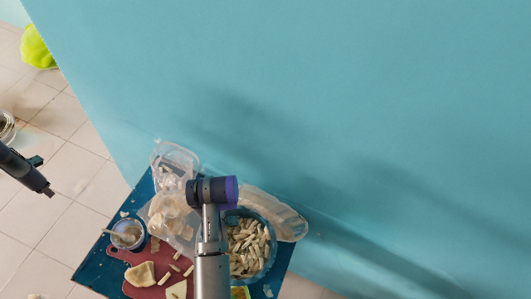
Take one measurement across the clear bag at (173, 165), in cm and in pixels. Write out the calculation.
True size ≈ 15.7 cm
Edge pixels: (151, 168), (199, 162)
Apparent size = √((199 − 151)² + (168 − 162)²) = 48 px
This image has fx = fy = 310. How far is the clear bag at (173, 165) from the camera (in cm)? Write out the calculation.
Depth = focal length × true size ÷ apparent size = 310 × 15.7 ÷ 48 = 101.4 cm
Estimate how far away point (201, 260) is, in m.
0.60
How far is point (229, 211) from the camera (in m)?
1.02
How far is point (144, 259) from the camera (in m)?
1.00
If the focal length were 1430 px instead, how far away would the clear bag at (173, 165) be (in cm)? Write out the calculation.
Depth = focal length × true size ÷ apparent size = 1430 × 15.7 ÷ 48 = 467.7 cm
